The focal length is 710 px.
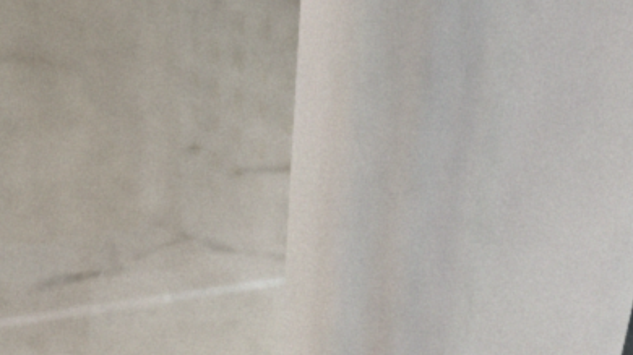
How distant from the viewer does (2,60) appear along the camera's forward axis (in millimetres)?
117

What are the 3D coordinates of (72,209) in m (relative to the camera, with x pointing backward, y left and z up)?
(-0.128, 0.043, -0.006)

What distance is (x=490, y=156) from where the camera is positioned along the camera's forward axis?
2.2 cm

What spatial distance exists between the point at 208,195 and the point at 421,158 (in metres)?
0.114

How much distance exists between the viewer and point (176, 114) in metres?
0.127

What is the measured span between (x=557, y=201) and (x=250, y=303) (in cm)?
12.5

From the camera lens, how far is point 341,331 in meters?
0.025

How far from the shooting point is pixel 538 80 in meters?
0.021

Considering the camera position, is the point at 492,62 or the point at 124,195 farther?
the point at 124,195

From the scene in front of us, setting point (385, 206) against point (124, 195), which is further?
point (124, 195)

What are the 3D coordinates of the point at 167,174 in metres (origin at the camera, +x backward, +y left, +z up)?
(-0.130, 0.027, 0.001)

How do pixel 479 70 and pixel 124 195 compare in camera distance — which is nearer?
pixel 479 70

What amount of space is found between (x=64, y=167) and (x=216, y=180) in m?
0.026

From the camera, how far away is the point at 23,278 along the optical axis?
13.0 centimetres

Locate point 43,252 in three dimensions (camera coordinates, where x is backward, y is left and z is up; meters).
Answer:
(-0.129, 0.048, -0.013)

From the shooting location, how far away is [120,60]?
12.1 cm

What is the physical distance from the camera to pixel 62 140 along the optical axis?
0.405ft

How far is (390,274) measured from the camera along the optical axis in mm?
23
